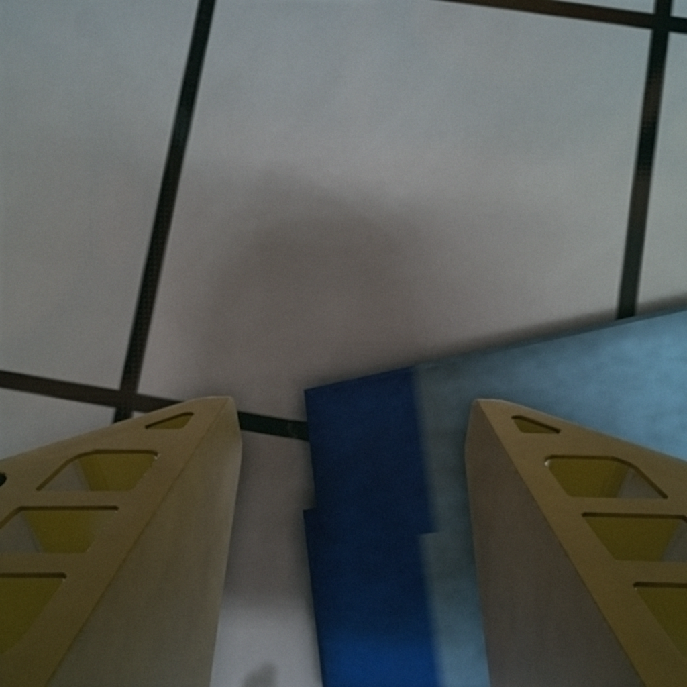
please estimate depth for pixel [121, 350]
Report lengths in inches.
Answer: 4.9
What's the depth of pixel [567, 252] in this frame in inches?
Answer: 4.9
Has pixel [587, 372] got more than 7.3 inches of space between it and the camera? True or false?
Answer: false
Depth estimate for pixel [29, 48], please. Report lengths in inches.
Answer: 5.2
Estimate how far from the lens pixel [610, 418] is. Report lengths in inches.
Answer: 4.5
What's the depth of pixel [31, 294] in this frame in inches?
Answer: 4.9
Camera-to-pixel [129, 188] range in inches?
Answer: 5.0
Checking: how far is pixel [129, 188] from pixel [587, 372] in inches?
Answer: 4.1
